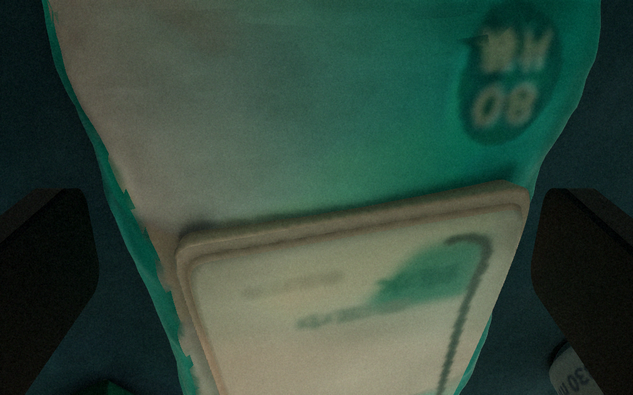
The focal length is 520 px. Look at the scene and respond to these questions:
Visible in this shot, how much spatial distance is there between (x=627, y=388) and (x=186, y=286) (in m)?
0.07

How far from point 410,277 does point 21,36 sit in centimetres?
9.3

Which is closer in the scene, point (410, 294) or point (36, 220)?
point (36, 220)

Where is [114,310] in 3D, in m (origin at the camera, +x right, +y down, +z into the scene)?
(-0.068, 0.038, 0.173)

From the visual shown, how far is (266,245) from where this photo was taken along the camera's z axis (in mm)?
88

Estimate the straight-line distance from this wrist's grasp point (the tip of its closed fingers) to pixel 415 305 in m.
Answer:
0.03

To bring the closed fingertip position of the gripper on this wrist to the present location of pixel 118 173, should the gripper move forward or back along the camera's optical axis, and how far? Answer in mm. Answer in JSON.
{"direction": "back", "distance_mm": 24}

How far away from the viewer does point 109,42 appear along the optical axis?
0.07 metres

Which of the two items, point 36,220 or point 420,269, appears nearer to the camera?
point 36,220

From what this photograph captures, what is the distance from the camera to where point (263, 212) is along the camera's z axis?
88mm

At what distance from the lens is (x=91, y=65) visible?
70mm

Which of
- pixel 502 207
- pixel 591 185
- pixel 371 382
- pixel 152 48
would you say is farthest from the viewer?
pixel 591 185

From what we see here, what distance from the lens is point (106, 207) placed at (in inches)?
5.59

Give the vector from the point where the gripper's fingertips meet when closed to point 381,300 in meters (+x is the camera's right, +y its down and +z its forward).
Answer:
(0.014, 0.016, 0.000)

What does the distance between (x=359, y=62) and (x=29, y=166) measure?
93mm

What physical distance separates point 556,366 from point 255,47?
0.865ft

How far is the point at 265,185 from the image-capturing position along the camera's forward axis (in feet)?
0.28

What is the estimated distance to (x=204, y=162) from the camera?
8.1 centimetres

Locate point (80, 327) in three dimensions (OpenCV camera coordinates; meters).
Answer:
(-0.080, 0.044, 0.175)

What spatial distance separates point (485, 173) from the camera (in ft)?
0.32

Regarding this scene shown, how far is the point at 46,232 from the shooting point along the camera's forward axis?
3.24 inches

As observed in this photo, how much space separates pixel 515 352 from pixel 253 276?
22.3cm

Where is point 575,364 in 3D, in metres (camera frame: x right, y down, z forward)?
(0.131, 0.084, 0.260)

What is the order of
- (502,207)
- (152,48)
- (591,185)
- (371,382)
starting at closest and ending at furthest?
(152,48)
(502,207)
(371,382)
(591,185)

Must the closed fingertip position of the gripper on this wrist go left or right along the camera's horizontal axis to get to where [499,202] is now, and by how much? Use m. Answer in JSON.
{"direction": "right", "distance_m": 0.034}

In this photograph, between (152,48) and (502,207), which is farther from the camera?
(502,207)

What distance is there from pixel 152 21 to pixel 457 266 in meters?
0.07
